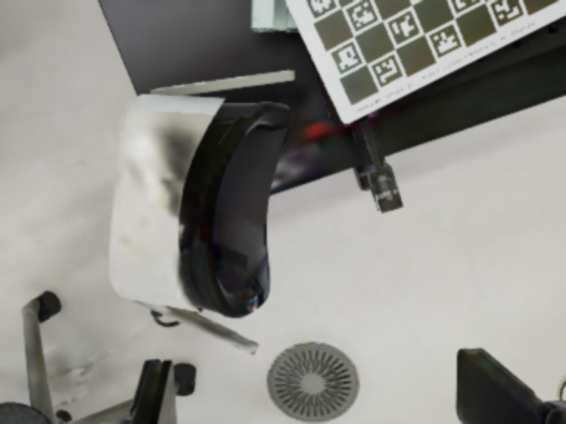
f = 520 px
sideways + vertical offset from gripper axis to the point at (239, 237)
Left: 0.6 cm and down: 1.7 cm
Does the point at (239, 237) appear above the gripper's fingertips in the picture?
Yes
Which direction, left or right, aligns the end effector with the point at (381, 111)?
Right
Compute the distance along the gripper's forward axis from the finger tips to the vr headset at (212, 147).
19.0 cm
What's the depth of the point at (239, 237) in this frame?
43.3 cm
